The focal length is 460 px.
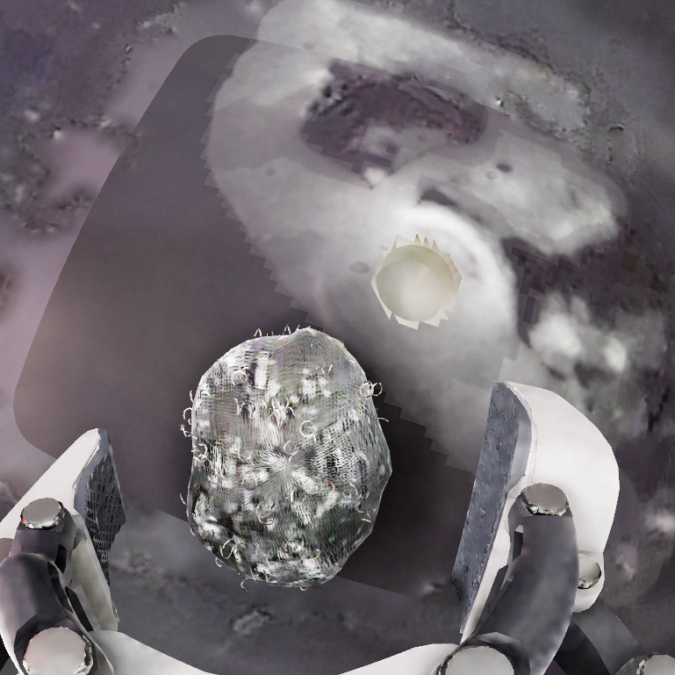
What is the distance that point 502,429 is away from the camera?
8.7 cm

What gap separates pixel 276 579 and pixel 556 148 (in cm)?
18.3

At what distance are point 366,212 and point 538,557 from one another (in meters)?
0.127

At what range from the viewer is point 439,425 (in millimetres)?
145

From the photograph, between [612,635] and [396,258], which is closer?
[612,635]

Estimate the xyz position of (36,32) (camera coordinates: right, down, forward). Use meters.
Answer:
(-0.124, -0.127, 0.135)

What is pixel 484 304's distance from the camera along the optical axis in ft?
0.492

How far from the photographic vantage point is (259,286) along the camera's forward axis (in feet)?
0.492

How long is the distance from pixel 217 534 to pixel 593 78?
22.5cm

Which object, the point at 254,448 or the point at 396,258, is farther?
the point at 396,258

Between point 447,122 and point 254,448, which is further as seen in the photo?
point 447,122

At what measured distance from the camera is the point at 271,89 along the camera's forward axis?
164 millimetres

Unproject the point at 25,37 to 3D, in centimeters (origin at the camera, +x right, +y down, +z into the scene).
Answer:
(-12.7, -12.3, 13.1)

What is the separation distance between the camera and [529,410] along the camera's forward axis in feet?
0.258

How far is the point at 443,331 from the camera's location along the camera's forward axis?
5.88 inches

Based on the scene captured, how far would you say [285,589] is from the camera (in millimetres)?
131

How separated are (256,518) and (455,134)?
0.150m
